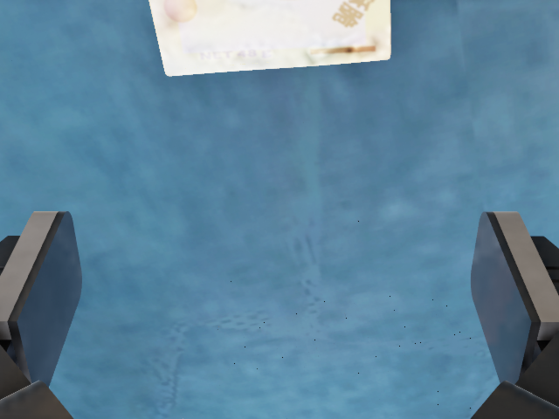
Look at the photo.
Query: For this image, is point (161, 195) less than 20 cm away from the camera?
Result: No.
Query: Checking: how far is point (191, 374) from my camera right now? Measure in cm. Digits only.
Result: 40.4
Query: camera distance: point (169, 342) less than point (277, 116)?
Result: No.
Query: Estimate the true distance between point (161, 195) and point (45, 177). Measure in cm. Digits only.
Result: 4.7
Query: Depth to point (261, 148), please. Measure in cm. Digits only.
Result: 30.9
Query: the camera and point (45, 177) more than 50 cm apart?
Result: No.
Query: How far off is point (277, 116) from point (169, 342)? Measure in cm. Digits only.
Result: 14.5
Query: What is the distance between the camera and point (396, 199)? Measure in cm. Digits only.
Result: 32.8
